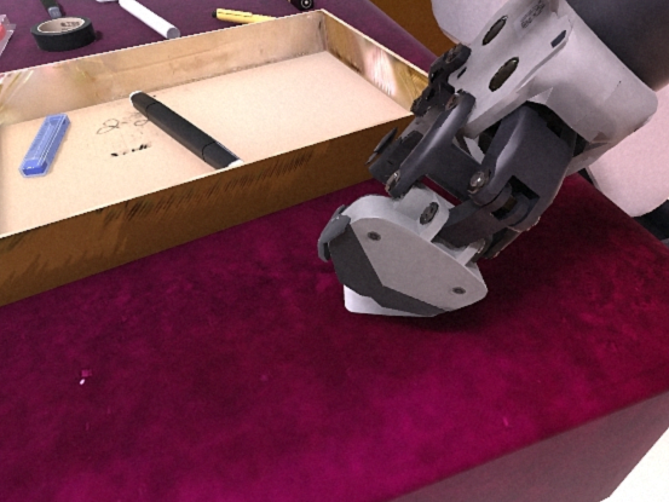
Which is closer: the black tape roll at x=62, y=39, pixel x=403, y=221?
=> It's pixel x=403, y=221.
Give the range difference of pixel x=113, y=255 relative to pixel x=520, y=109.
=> Roughly 0.122 m.
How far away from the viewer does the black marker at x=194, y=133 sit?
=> That's 0.327 m.
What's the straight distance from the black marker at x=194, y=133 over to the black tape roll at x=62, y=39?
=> Just about 0.270 m.
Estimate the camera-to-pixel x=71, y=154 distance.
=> I'd estimate 0.341 m.
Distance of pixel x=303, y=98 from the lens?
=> 0.391 m or so.
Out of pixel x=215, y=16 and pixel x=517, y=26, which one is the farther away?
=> Pixel x=215, y=16 is further away.
